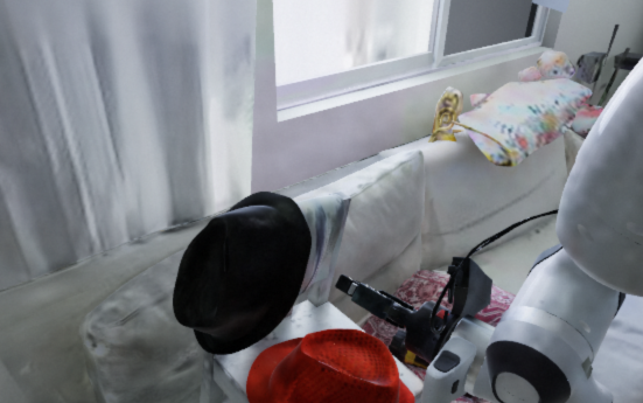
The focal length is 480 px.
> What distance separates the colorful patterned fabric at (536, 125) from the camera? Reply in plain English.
The camera sees the colorful patterned fabric at (536, 125) at a depth of 148.5 centimeters.
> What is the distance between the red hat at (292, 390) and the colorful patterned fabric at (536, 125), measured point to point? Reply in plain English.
The distance separating the red hat at (292, 390) and the colorful patterned fabric at (536, 125) is roughly 117.7 centimeters.
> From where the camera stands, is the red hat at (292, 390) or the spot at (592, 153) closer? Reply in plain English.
Depth-wise, of the red hat at (292, 390) and the spot at (592, 153), the nearer is the spot at (592, 153).
